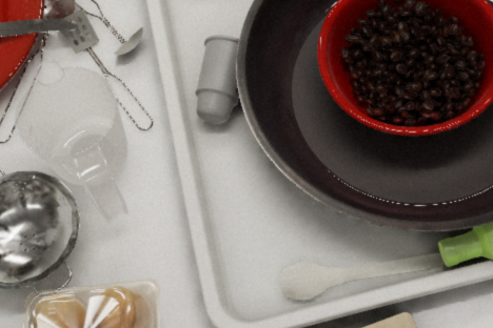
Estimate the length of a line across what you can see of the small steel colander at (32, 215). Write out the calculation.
Real span ≈ 9.9 cm
Edges: (32, 171), (32, 288)
Apparent span = 288 - 171 = 117 px
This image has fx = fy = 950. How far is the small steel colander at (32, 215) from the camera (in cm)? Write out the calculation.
Depth = focal length * real span / apparent span = 950 * 9.9 / 117 = 80.4 cm
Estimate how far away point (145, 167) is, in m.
0.83
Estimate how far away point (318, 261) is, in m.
0.78
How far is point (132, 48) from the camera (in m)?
0.88
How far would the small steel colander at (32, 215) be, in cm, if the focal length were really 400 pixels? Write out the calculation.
Depth = focal length * real span / apparent span = 400 * 9.9 / 117 = 33.8 cm
